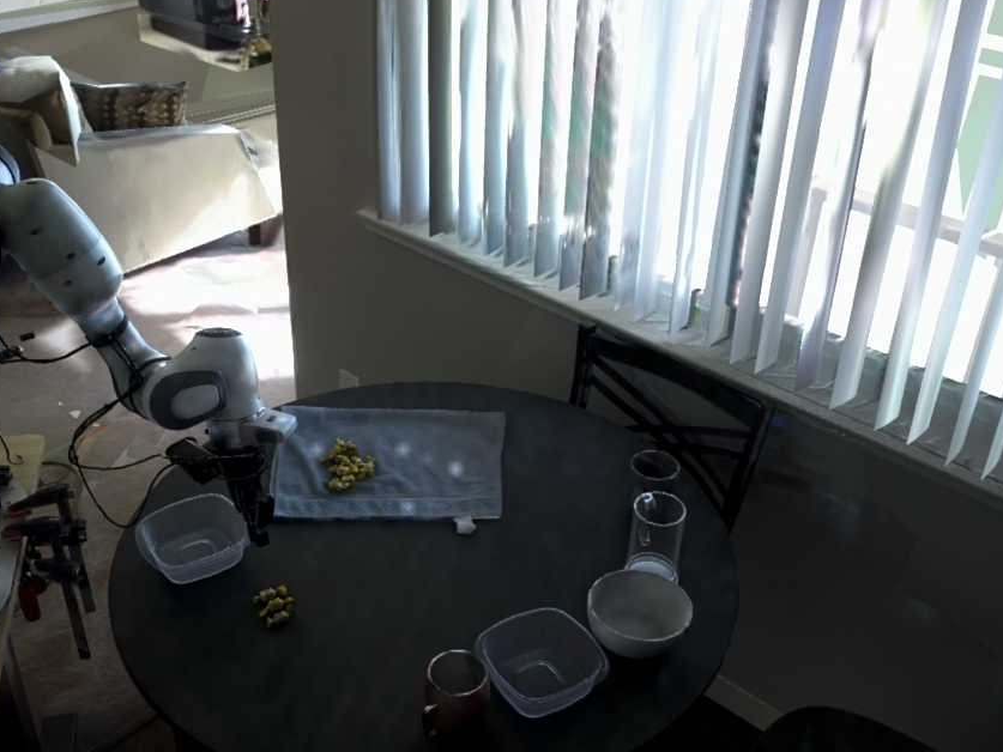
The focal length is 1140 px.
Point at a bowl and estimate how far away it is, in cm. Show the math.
Position in the image: (638, 612)
Edge pixels: (587, 614), (692, 614)
Span in the image = 692 - 587 = 105 px
Actual span: about 16.3 cm
Distance = focal length * actual span / span in the image = 1140 * 16.3 / 105 = 177.0 cm
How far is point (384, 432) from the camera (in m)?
2.246
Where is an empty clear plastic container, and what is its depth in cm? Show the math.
Position in the image: (527, 659)
Edge pixels: (517, 614), (569, 705)
Span in the image = sqrt((569 - 517)^2 + (705 - 614)^2) = 105 px
Actual span: about 16.5 cm
Distance = focal length * actual span / span in the image = 1140 * 16.5 / 105 = 179.1 cm
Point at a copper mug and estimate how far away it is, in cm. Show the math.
Position in the image: (449, 686)
Edge pixels: (454, 737), (459, 650)
Span in the image = sqrt((459 - 454)^2 + (737 - 650)^2) = 87 px
Actual span: about 12.0 cm
Distance = focal length * actual span / span in the image = 1140 * 12.0 / 87 = 157.2 cm
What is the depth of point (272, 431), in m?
1.711
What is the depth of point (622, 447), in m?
2.257
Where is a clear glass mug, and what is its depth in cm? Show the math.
Position in the image: (664, 538)
Edge pixels: (630, 531), (681, 539)
Span in the image = sqrt((681 - 630)^2 + (539 - 531)^2) = 52 px
Actual span: about 8.4 cm
Distance = focal length * actual span / span in the image = 1140 * 8.4 / 52 = 184.2 cm
